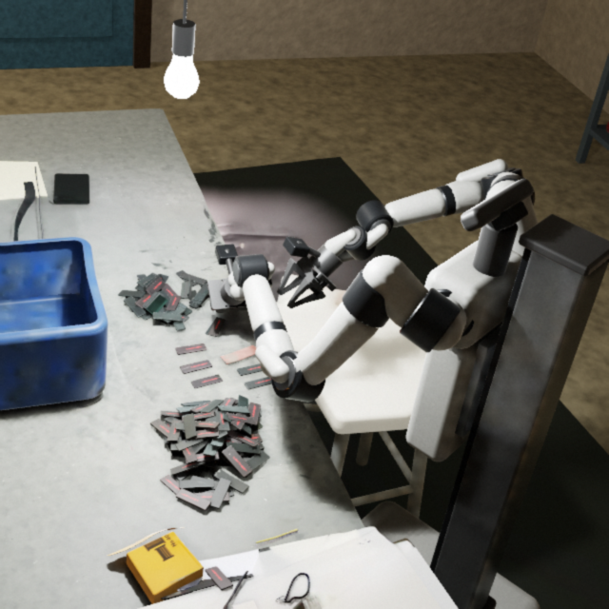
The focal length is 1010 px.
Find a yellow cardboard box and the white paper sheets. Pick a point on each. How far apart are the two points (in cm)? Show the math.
Yellow cardboard box: pixel (150, 561), depth ≈ 166.5 cm
White paper sheets: pixel (360, 579), depth ≈ 169.1 cm
Gap across the image ≈ 34.9 cm
Depth gap = 169.1 − 166.5 = 2.6 cm
Straight-line distance = √(gap across the image² + depth gap²) = √(34.9² + 2.6²) = 35.0 cm
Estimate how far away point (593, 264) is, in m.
1.60
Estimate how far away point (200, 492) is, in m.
1.84
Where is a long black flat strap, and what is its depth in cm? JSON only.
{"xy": [26, 205], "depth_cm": 253.2}
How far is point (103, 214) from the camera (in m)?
2.54
